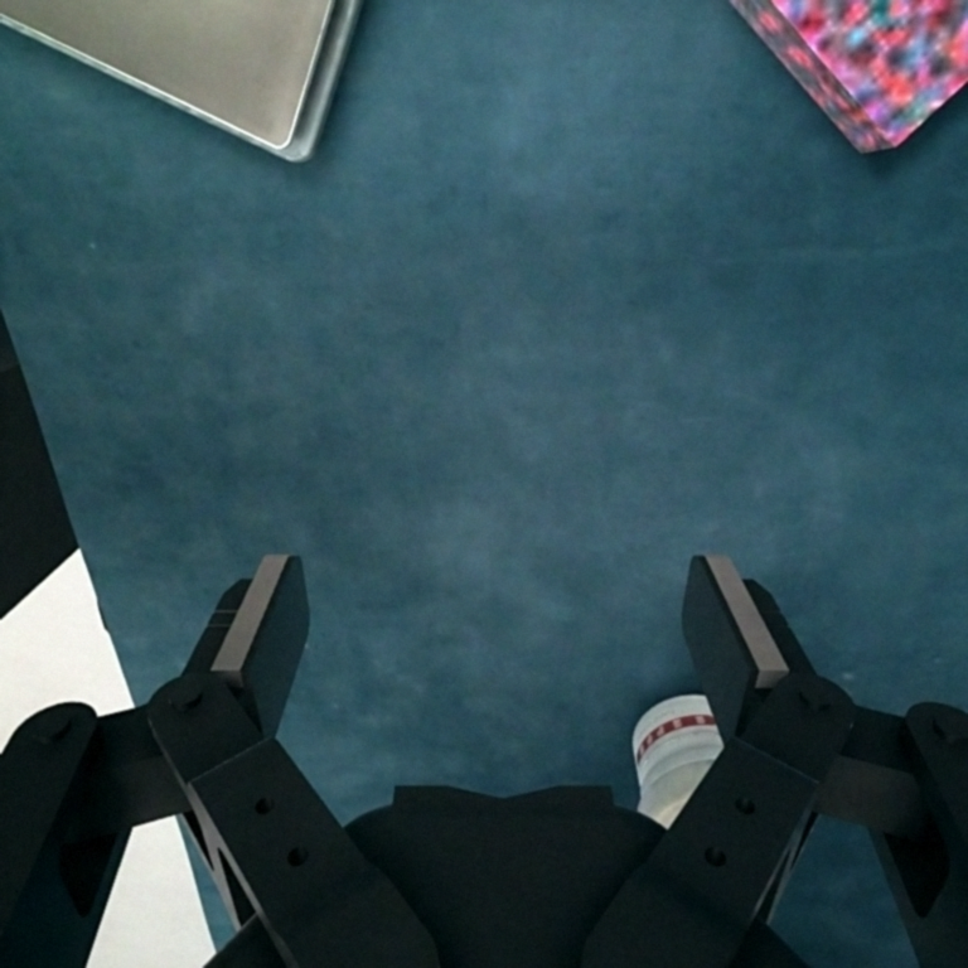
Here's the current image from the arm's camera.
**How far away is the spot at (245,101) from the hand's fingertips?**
141 mm.

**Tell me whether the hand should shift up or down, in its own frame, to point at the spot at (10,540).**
For pointing at the spot at (10,540), the required vertical shift in the end effector's frame is down.

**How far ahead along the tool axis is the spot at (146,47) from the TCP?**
Approx. 83 mm.

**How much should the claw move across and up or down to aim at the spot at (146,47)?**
I'd say 90 mm to the left and 107 mm up.

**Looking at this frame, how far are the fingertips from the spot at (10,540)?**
398 mm away.

